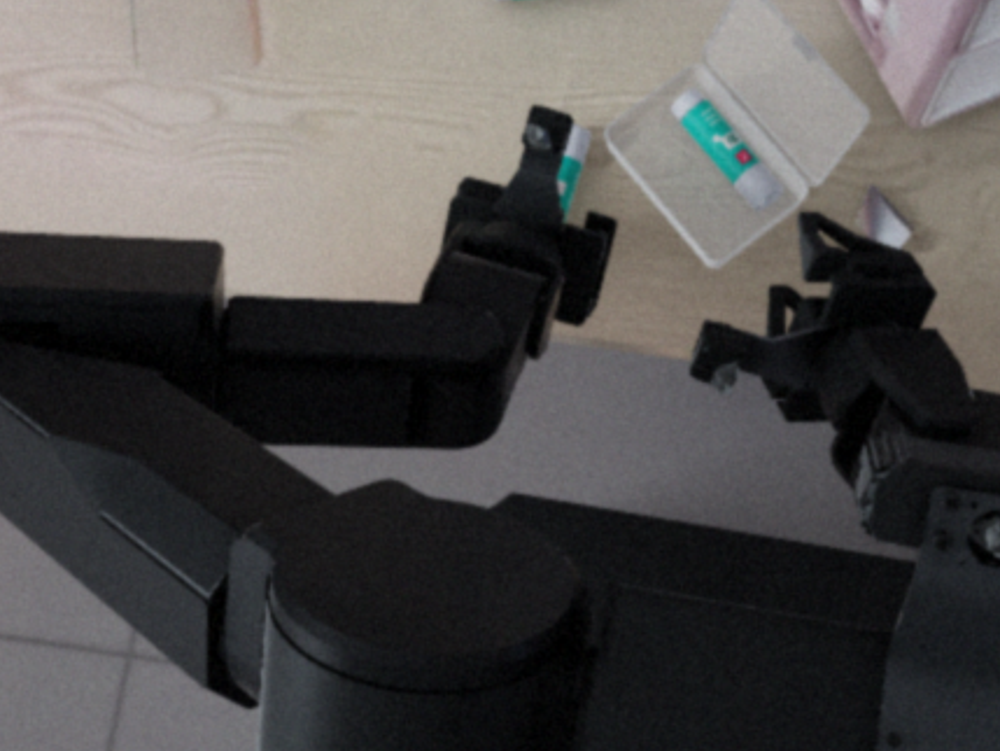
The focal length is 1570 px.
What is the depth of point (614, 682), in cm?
56.8
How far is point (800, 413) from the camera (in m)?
0.92
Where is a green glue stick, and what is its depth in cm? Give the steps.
Position in the image: (758, 192)
Edge pixels: (706, 125), (772, 202)
Size in pixels = √((772 − 706)² + (202 − 125)²) = 101 px
Physical size ≈ 7.1 cm
Distance from the camera = focal length × physical size ÷ size in pixels = 1570 × 7.1 ÷ 101 = 110.4 cm
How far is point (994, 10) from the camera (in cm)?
97.2
